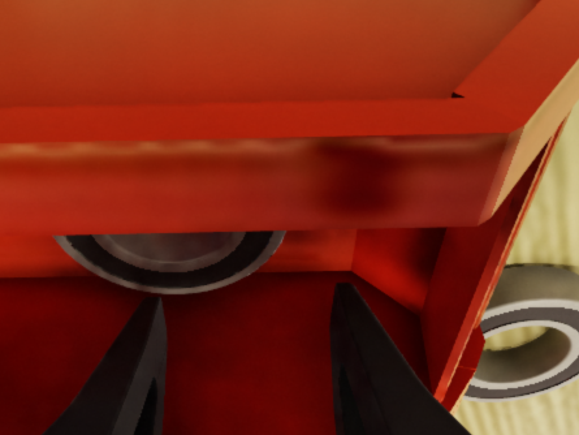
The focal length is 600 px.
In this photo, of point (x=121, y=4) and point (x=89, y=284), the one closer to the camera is point (x=121, y=4).
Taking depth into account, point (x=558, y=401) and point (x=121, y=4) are 21.5 centimetres apart.
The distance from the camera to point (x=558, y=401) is 23.0 centimetres.
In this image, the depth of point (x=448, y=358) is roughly 13.0 centimetres.
